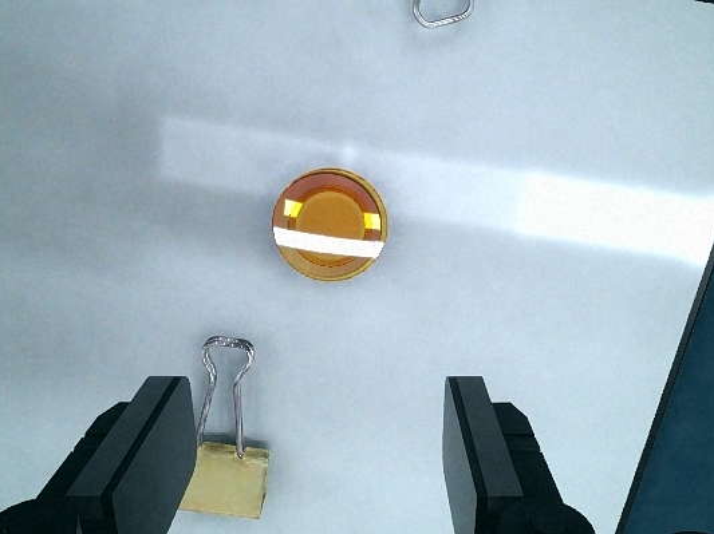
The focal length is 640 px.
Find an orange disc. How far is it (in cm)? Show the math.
Location: (327, 202)
Opposite edges: (273, 224), (388, 224)
Size in the image = 388 - 273 = 115 px
Actual size ≈ 3.0 cm
Depth = focal length × actual size / size in the image = 640 × 3.0 / 115 = 16.7 cm
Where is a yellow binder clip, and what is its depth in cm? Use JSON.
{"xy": [232, 478], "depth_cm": 19.7}
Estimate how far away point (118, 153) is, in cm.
17.4
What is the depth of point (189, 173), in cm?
17.6
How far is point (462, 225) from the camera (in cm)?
18.0
